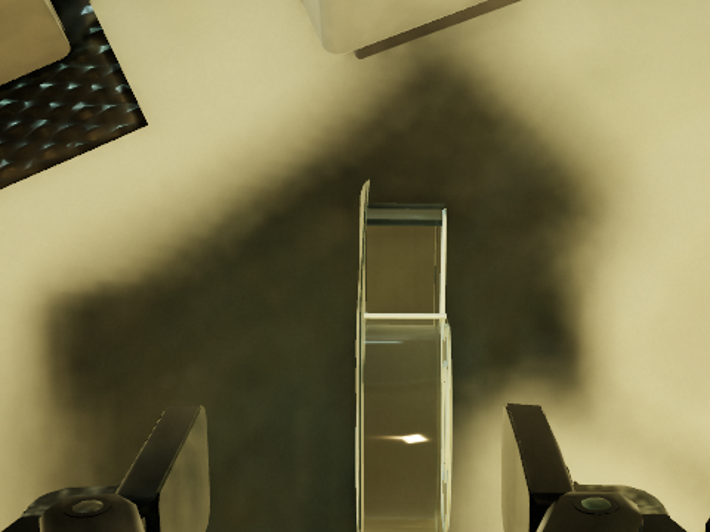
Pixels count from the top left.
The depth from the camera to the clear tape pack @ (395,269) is 12.3 inches.
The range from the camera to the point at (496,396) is 12.3 inches.
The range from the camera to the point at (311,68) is 13.7 inches.
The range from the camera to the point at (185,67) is 13.8 inches.
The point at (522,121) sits 13.4 inches from the camera.
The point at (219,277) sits 12.9 inches from the camera.
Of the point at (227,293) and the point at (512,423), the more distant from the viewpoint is the point at (227,293).
